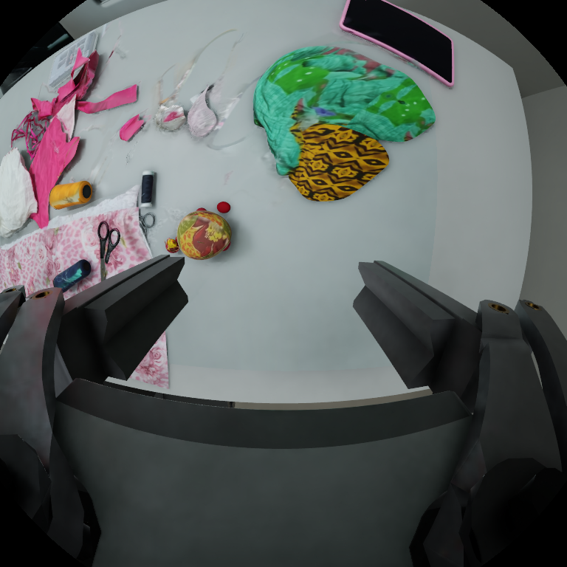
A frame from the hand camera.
Find the distance between the green patterned cloth located at x=331, y=82 and the orange black patterned cloth located at x=339, y=170. Give it in centimeters. Best guess: 14.0 centimetres.
Which is closest to the camera between the bright pink garment located at x=47, y=173 and the pink-edged black screen located at x=372, y=30? Closer: the pink-edged black screen
Looking at this photo, what's the depth of the green patterned cloth located at x=331, y=82? Give it in centimeters. The camera is 25.2 centimetres from the green patterned cloth located at x=331, y=82.
